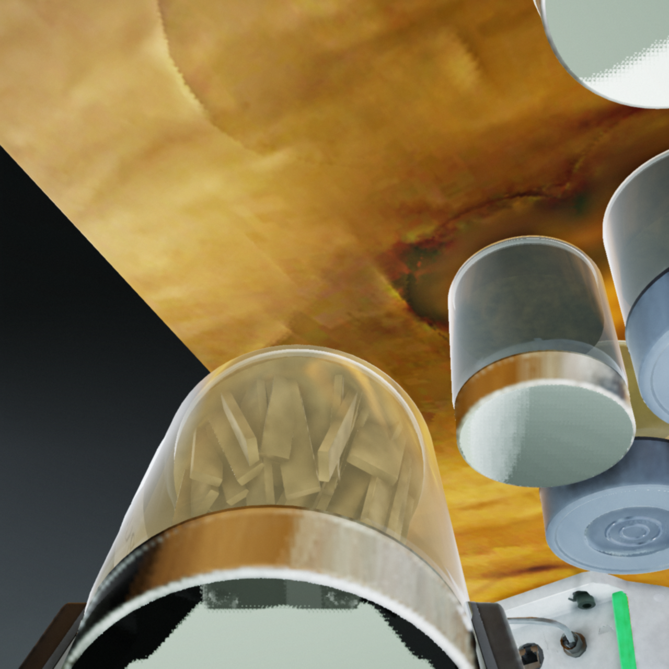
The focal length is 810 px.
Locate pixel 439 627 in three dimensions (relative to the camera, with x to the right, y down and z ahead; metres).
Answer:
(0.016, 0.043, 0.119)

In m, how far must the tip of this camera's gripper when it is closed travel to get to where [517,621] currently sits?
0.439

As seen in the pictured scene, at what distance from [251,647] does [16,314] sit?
136.9cm

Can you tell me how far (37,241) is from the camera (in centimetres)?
126.8

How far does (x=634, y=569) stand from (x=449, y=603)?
0.305 m

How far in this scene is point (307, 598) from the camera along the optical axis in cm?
11.5

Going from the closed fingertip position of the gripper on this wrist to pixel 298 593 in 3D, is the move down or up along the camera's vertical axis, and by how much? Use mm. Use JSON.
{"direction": "up", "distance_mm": 23}

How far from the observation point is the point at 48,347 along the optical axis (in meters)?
1.432

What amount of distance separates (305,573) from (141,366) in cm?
139.3

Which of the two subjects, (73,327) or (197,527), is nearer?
(197,527)

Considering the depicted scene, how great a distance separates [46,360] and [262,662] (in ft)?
4.694

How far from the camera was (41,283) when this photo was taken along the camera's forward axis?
1328mm

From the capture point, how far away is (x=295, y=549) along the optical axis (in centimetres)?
11.9

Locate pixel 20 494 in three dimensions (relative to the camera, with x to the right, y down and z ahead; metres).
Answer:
(-0.682, 0.348, 1.747)

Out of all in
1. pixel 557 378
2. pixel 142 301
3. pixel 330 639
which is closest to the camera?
pixel 330 639

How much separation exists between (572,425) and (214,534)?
225 mm

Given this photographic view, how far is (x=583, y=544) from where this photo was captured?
384mm

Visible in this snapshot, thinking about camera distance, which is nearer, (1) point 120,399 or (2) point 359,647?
(2) point 359,647

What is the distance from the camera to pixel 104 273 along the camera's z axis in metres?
1.312

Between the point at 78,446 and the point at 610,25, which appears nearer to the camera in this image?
the point at 610,25

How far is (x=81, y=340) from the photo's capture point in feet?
4.656

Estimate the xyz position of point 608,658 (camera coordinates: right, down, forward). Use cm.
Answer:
(19.0, 22.5, 55.9)

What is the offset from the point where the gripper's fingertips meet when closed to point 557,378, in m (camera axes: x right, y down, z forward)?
(0.094, -0.043, 0.142)

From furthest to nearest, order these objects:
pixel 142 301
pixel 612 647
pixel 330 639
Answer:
pixel 142 301
pixel 612 647
pixel 330 639

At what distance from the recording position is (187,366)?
4.801 feet

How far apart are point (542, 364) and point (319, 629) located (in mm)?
211

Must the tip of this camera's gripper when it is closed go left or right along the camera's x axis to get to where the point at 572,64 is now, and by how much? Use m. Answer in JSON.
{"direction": "right", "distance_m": 0.070}
